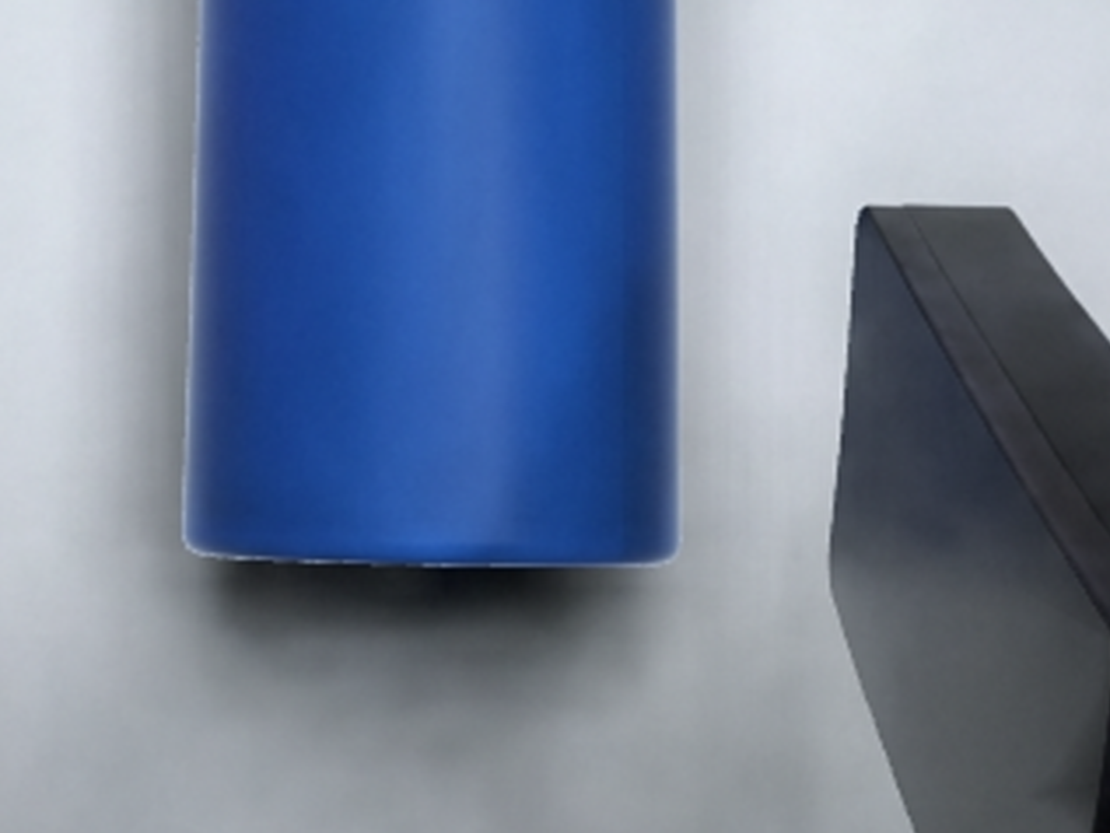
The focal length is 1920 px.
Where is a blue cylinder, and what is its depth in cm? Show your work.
Location: (474, 99)
Edge pixels: (200, 26), (678, 26)
Apparent span = 678 - 200 = 478 px
True span ≈ 2.8 cm
Distance = focal length * true span / apparent span = 1920 * 2.8 / 478 = 11.2 cm
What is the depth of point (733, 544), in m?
0.130
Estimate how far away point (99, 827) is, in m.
0.128
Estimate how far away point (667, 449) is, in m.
0.109
